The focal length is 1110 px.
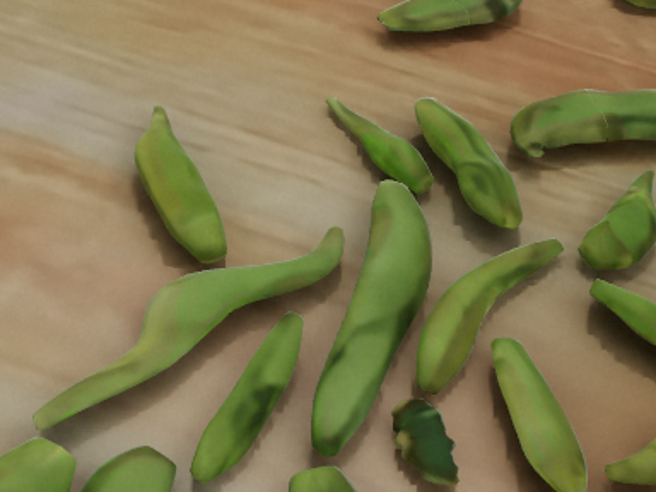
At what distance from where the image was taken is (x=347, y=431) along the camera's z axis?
0.713 feet

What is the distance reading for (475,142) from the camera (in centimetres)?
28.3

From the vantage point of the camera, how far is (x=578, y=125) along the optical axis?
29.4 centimetres

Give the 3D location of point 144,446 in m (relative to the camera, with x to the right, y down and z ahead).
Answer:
(-0.035, 0.038, 0.210)

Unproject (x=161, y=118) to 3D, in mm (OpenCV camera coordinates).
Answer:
(-43, -33, 284)

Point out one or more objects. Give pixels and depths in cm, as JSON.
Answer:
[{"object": "green bean pod", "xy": [185, 192], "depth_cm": 25.6}]

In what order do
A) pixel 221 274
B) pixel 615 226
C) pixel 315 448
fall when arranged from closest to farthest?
pixel 315 448 → pixel 221 274 → pixel 615 226

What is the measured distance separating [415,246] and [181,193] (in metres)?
0.06

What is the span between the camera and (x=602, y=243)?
0.26 metres

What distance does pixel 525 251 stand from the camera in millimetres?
261

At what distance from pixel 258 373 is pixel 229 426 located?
0.01 m

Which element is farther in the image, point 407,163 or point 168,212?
point 407,163

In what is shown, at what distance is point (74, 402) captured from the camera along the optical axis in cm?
21.4

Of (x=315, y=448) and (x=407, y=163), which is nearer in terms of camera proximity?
(x=315, y=448)

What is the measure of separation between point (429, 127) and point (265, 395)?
0.10 meters

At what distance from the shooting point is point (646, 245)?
0.27m

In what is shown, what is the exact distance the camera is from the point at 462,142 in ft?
0.93
